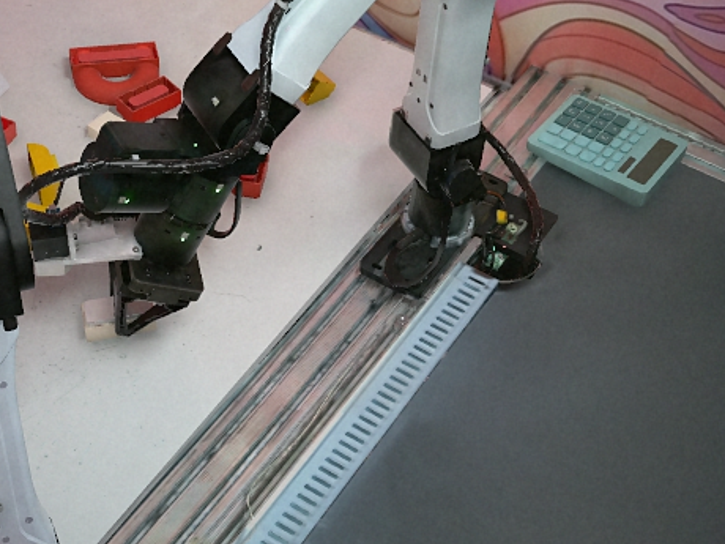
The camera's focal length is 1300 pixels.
Operator: Along the viewing direction, how far away is the teal calculator at [617, 147], in metres? No need to be exact.
Robot: 1.4 m
Operator: Along the viewing direction, how far away is the red toy brick at [136, 100], in metres? No need to be exact.
Robot: 1.4 m
Operator: Along the viewing direction, how far away is the point at [714, 519], in metres? No need to be exact.
Robot: 1.1 m
Operator: Along the viewing direction, how far away is the point at [117, 249], in metres? No need to be exact.
Robot: 1.1 m
Operator: Along the viewing direction, how far away is the point at [423, 290], in metres? No need to be exact.
Robot: 1.3 m
Operator: Along the viewing direction, how far away is the point at [574, 451], in metres? No need to be exact.
Robot: 1.2 m
